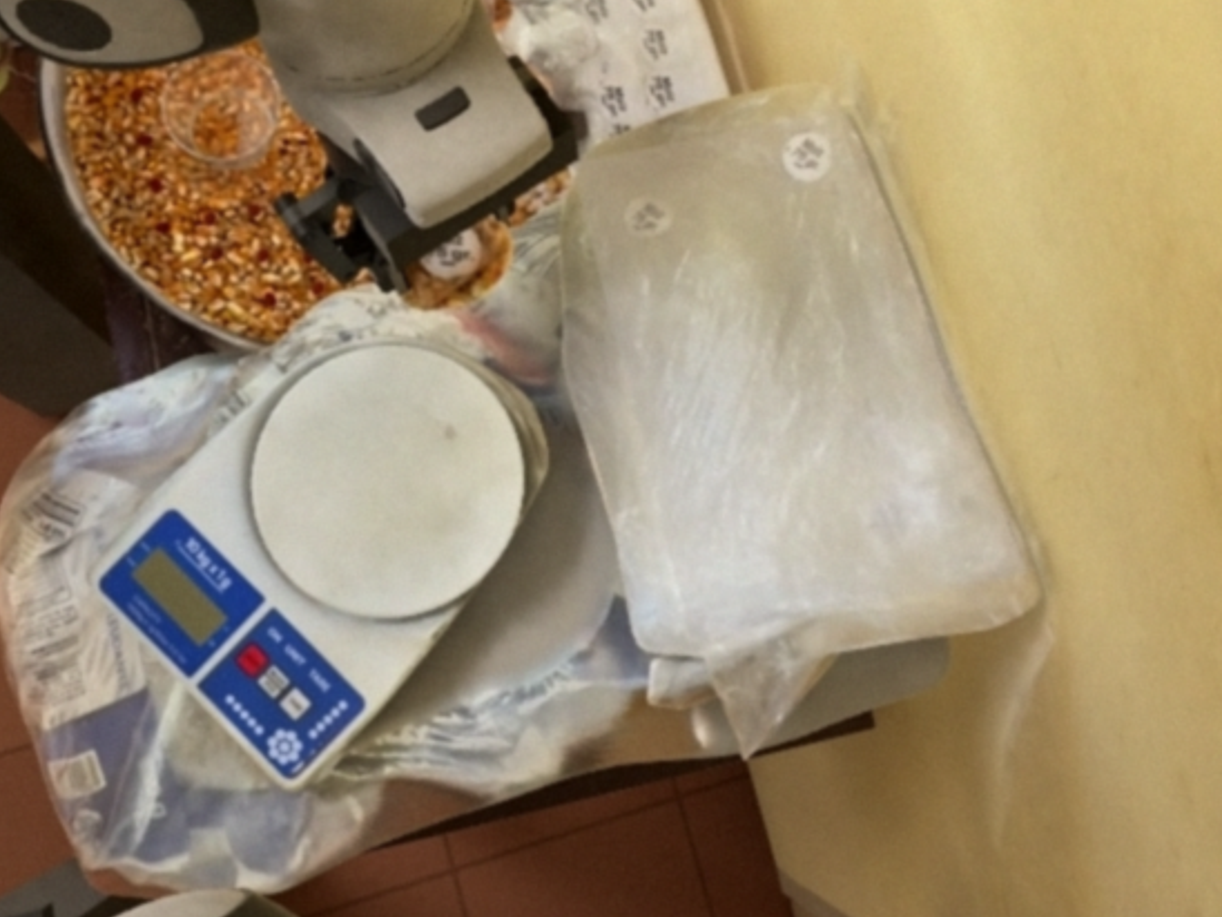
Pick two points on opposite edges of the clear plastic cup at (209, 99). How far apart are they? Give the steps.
Real size ≈ 8.4 cm
Edge pixels: (167, 80), (273, 129)
Size in pixels = √((273 − 167)² + (129 − 80)²) = 117 px
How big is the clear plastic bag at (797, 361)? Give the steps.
Real size ≈ 26.6 cm
Edge pixels: (739, 129), (859, 604)
Size in pixels = √((859 − 739)² + (604 − 129)²) = 490 px
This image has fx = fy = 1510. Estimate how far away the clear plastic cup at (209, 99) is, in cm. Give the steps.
Distance from the camera = focal length × real size / size in pixels = 1510 × 8.4 / 117 = 108.4 cm
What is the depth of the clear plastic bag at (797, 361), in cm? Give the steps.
Distance from the camera = focal length × real size / size in pixels = 1510 × 26.6 / 490 = 82.0 cm
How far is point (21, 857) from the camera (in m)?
1.664
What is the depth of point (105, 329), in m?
1.510
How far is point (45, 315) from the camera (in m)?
1.352
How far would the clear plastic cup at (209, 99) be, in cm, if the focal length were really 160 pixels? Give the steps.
Distance from the camera = focal length × real size / size in pixels = 160 × 8.4 / 117 = 11.5 cm
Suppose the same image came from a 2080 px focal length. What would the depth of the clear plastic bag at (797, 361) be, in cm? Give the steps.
Distance from the camera = focal length × real size / size in pixels = 2080 × 26.6 / 490 = 112.9 cm
